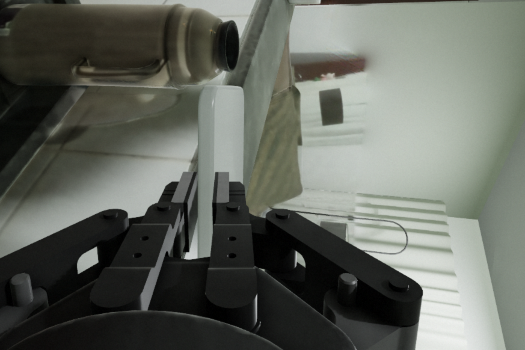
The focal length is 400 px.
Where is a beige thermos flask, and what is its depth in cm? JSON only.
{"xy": [156, 39], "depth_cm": 42.9}
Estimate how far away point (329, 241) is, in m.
0.13
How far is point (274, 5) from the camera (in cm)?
69.8
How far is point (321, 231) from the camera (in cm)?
13.4
